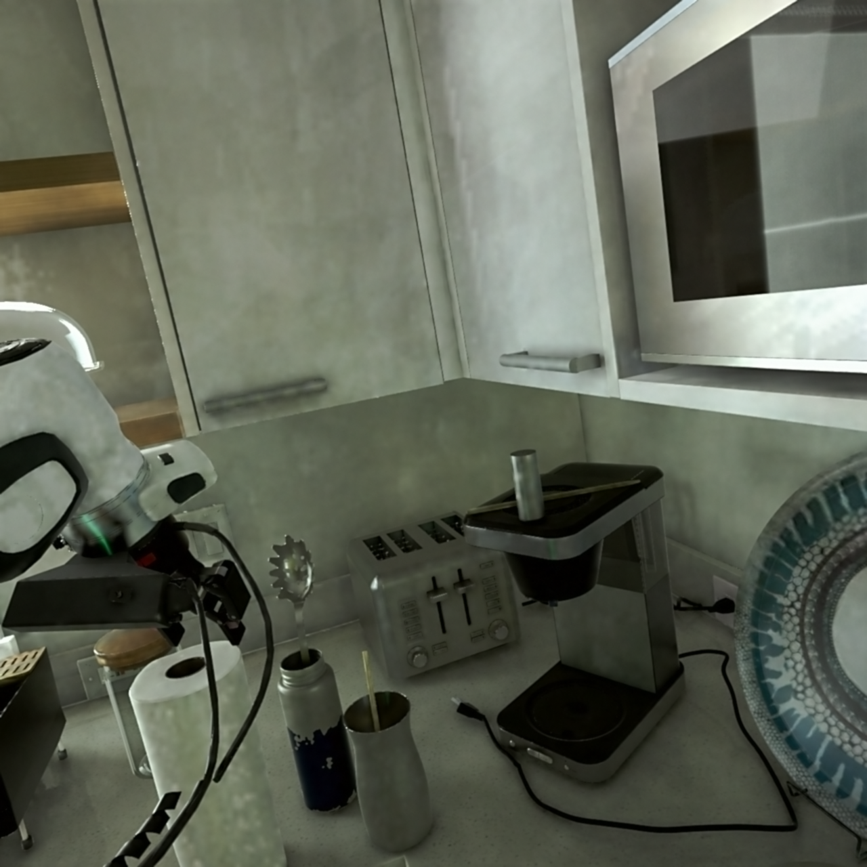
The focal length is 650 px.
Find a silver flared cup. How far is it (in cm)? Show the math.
Position in the image: (389, 752)
Edge pixels: (356, 777), (422, 764)
Apparent size = √((422 - 356)² + (777 - 764)²) = 67 px
Real size ≈ 7.9 cm
Distance from the camera = focal length · real size / apparent size = 650 · 7.9 / 67 = 76.6 cm
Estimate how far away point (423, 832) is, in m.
0.773
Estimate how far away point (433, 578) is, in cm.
110.1
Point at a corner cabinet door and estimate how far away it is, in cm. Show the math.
Position in the image: (297, 286)
Edge pixels: (149, 216), (406, 164)
Apparent size = √((406 - 149)² + (216 - 164)²) = 262 px
Real size ≈ 37.0 cm
Distance from the camera = focal length · real size / apparent size = 650 · 37.0 / 262 = 91.8 cm
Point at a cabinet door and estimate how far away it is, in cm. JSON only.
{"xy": [498, 103], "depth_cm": 73.5}
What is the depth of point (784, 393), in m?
0.435
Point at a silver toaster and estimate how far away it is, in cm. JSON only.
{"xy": [397, 584], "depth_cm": 108.0}
